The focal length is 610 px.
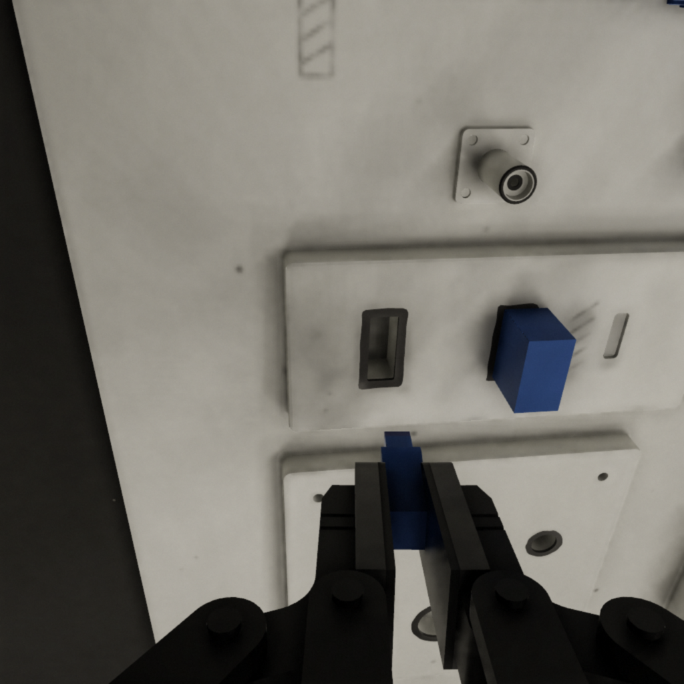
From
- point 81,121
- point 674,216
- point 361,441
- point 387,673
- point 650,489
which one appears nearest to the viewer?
point 387,673

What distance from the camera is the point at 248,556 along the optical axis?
20.3cm

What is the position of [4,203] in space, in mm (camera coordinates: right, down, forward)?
(-79, -33, 142)

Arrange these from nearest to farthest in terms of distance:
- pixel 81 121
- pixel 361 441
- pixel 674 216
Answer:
pixel 81 121, pixel 674 216, pixel 361 441

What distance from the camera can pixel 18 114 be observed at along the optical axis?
13.3cm

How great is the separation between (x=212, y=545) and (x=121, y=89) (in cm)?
13.9

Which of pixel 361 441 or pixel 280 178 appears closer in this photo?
pixel 280 178

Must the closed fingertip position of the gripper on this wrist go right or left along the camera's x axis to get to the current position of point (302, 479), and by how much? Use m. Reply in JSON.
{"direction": "left", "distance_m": 0.025}

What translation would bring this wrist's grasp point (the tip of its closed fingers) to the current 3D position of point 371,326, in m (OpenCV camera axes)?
(-0.005, -0.042, 0.033)

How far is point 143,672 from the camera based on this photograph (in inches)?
3.18

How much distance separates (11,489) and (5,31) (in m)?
0.129

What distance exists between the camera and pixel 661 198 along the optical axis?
15.5 centimetres

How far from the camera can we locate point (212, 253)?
147 mm

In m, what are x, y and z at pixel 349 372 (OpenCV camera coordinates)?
(0.002, 0.008, 0.160)

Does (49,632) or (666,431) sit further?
(49,632)

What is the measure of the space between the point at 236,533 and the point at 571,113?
15.5 centimetres

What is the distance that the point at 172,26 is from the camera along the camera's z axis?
0.122 meters

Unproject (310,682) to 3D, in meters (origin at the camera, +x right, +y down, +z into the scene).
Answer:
(-0.004, 0.045, 0.079)

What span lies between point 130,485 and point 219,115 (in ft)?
0.363

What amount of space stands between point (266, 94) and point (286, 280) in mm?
41

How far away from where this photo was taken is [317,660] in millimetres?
83

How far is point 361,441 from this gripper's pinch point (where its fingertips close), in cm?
5.2

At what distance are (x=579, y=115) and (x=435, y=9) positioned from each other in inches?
1.67

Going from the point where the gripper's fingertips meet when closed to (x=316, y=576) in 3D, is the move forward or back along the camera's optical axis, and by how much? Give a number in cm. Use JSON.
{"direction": "back", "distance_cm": 2.7}

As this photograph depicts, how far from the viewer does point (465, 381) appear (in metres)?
0.166

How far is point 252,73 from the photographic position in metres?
0.128

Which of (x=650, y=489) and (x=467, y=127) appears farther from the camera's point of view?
(x=650, y=489)
